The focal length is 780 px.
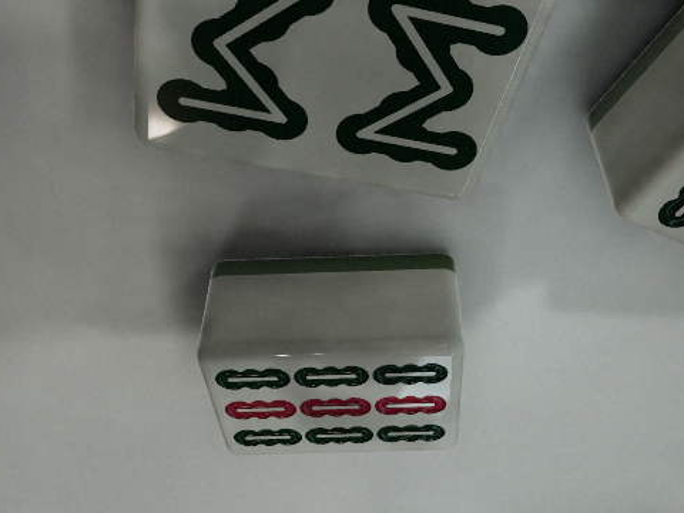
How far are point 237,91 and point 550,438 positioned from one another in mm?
130

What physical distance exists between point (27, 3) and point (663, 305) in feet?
0.398

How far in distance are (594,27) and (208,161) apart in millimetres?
62

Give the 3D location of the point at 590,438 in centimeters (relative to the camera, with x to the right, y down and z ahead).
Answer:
(6.0, 4.4, 18.5)

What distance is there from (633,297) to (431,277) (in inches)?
1.69

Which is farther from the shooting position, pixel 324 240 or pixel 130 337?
pixel 130 337

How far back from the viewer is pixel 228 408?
138 mm

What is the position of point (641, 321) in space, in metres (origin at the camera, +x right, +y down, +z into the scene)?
(0.060, 0.013, 0.153)

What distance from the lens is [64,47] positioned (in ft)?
0.368

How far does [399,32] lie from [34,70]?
59 millimetres

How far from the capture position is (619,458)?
0.192 metres

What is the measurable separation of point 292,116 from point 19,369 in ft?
0.349

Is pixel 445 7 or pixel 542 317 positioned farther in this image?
pixel 542 317

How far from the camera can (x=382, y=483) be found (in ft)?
0.664

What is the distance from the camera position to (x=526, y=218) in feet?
0.440

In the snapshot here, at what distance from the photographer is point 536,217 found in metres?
0.134

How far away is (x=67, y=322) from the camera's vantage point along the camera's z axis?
157mm

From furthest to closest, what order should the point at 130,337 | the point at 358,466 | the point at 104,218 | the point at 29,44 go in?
the point at 358,466, the point at 130,337, the point at 104,218, the point at 29,44

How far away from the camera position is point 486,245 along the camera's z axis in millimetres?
139

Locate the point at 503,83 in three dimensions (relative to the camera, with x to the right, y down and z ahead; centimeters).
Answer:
(1.8, -2.0, 8.8)

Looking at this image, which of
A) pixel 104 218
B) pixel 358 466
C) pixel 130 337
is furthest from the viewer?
pixel 358 466

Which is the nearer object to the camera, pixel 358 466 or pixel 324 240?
pixel 324 240

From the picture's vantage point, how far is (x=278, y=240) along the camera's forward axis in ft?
0.456
